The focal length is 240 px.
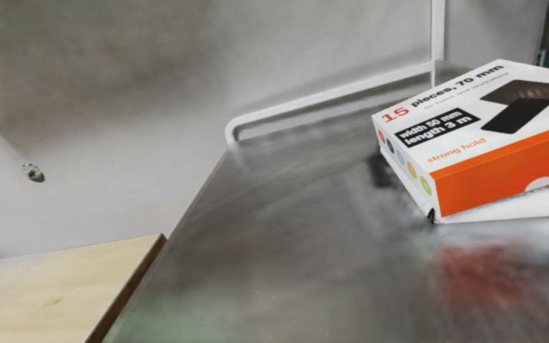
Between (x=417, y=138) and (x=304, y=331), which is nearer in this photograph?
(x=304, y=331)

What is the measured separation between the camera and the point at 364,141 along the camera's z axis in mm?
459

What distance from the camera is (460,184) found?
212 mm

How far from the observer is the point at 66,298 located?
330 millimetres

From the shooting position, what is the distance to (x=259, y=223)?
34.7 centimetres

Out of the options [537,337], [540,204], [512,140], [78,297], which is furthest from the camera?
[78,297]

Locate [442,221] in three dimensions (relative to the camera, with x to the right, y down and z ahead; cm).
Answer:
(17.5, 5.2, 25.2)

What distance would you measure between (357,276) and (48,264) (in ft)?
1.69

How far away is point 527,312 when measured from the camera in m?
0.17

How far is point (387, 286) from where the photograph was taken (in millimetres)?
216

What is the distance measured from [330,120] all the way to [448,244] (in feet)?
1.39

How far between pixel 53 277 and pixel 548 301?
590mm

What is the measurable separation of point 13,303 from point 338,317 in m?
0.47

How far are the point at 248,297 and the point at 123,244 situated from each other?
0.895 feet

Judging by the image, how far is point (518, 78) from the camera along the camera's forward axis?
0.26 metres

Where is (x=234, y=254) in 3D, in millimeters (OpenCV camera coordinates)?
(-52, 107, 309)

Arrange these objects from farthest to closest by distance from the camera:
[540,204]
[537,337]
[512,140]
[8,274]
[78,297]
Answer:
[8,274] → [78,297] → [540,204] → [512,140] → [537,337]

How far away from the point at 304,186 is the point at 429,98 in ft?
0.68

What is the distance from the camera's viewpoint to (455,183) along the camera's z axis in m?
0.21

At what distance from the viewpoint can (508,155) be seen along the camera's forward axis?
19.5 centimetres

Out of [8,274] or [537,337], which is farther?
[8,274]

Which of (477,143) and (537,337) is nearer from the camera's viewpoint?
(537,337)

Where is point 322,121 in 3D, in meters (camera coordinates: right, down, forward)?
(0.123, -0.130, 0.621)
